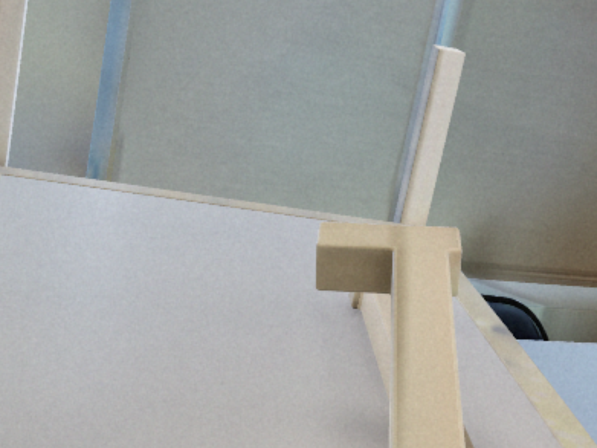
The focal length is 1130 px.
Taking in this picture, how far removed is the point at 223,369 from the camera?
0.41m

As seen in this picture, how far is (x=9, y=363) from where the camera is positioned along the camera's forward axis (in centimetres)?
38.8

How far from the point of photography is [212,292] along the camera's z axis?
1.599 feet

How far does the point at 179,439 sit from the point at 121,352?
66 mm

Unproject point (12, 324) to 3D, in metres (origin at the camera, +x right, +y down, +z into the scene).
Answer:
(-0.105, 0.037, 0.419)

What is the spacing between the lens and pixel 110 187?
24.23 inches

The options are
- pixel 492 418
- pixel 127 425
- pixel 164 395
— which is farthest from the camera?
pixel 492 418

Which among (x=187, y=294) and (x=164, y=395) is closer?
(x=164, y=395)

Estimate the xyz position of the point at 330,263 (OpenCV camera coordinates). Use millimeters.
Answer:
(9, 12, 330)

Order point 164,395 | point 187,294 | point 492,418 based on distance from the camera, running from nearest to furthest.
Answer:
point 164,395 → point 492,418 → point 187,294

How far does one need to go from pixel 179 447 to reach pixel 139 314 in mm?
107

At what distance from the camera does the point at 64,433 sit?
348 millimetres

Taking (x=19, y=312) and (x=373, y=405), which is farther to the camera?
(x=19, y=312)

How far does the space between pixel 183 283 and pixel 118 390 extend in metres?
0.12

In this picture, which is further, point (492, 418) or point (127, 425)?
point (492, 418)

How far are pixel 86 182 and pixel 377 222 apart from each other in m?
0.16

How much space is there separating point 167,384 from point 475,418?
0.369ft

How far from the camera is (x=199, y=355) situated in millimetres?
421

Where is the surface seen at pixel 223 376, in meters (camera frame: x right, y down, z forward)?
(-0.027, 0.055, 0.406)

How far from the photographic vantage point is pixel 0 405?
358 millimetres

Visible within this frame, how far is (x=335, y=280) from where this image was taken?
33.2 cm

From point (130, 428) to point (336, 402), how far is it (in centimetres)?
8.0

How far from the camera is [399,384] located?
0.26m
